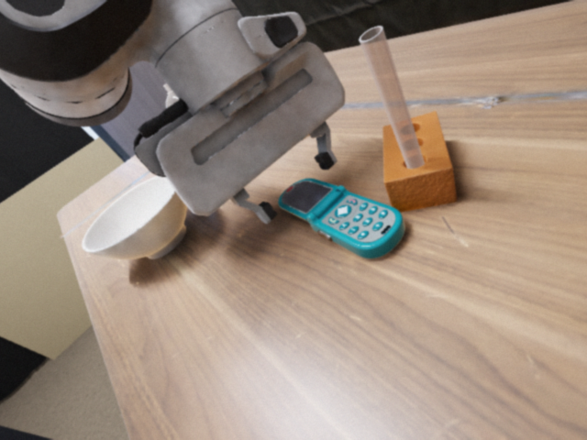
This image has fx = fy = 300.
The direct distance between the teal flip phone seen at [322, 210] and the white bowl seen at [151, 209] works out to 289 mm.
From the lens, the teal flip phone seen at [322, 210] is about 295 mm away.
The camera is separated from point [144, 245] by 359 mm.
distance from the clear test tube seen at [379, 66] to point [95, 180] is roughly 2000 mm
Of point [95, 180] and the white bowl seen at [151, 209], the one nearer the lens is the white bowl seen at [151, 209].
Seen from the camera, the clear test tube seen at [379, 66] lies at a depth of 189 mm.
